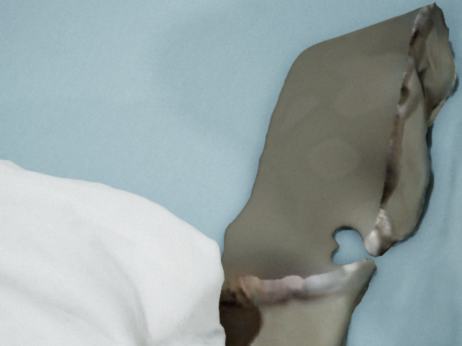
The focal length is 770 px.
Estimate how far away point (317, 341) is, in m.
0.442
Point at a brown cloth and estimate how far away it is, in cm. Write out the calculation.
Pixel: (390, 76)
Endpoints: (263, 147), (422, 209)
Apparent size = √((422 − 263)² + (209 − 147)²) = 171 px
Real size ≈ 11.6 cm
Distance = focal length × real size ÷ apparent size = 770 × 11.6 ÷ 171 = 52.2 cm
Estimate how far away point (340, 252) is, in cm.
49.2
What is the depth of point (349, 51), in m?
0.556
